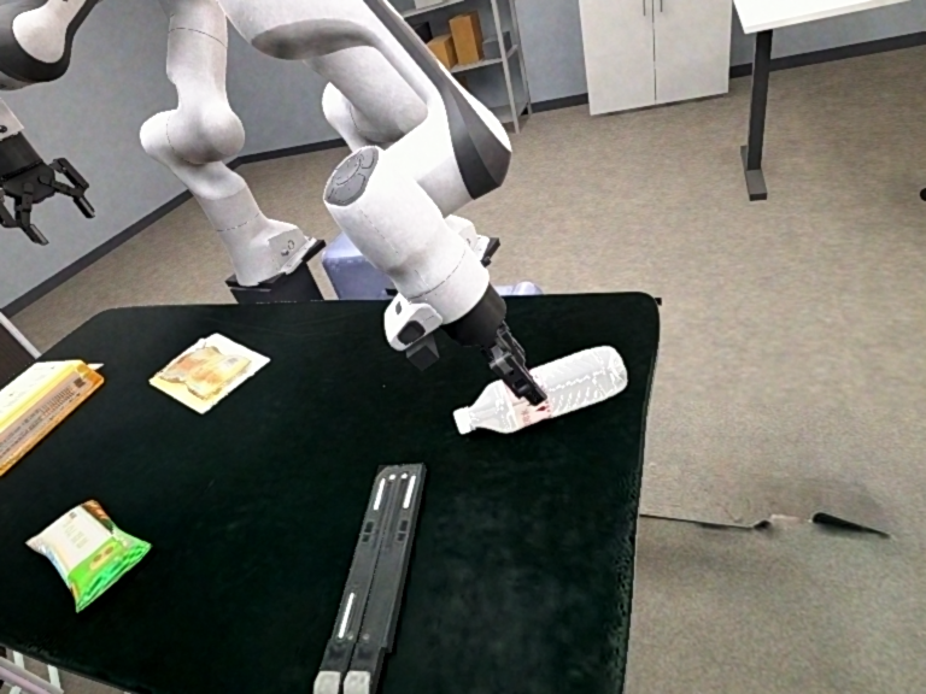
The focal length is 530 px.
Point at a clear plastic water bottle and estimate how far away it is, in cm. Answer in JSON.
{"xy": [497, 401], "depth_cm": 67.0}
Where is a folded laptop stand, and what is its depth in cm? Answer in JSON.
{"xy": [364, 612], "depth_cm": 54.4}
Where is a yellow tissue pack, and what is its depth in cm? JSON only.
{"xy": [27, 415], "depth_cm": 96.3}
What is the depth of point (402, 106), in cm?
77.3
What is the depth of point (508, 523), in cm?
59.6
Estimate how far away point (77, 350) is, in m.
1.251
